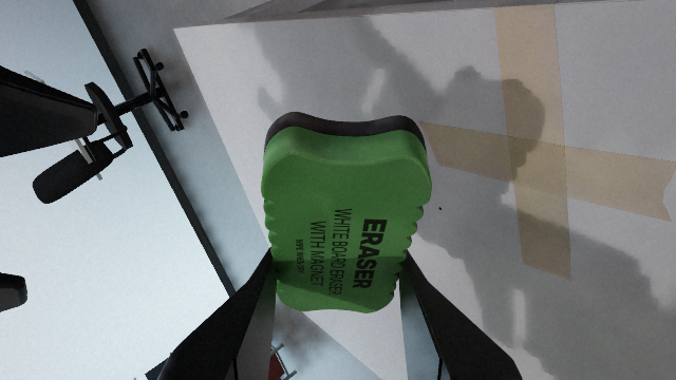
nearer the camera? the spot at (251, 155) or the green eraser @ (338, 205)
green eraser @ (338, 205)
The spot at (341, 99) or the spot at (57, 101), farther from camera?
spot at (341, 99)
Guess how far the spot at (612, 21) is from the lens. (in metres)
0.148
